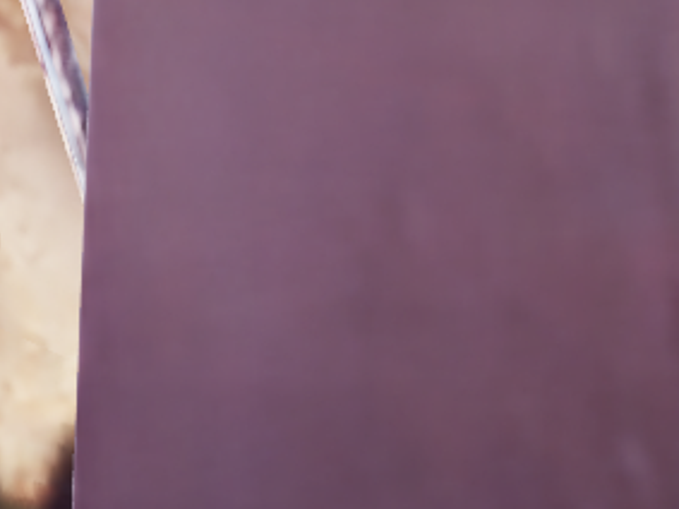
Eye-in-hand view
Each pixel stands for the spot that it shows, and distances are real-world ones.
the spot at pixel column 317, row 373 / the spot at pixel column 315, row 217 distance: 1.4 cm
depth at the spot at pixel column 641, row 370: 8.8 cm
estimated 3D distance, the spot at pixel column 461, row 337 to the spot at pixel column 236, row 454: 2.2 cm
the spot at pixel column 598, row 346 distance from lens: 8.8 cm
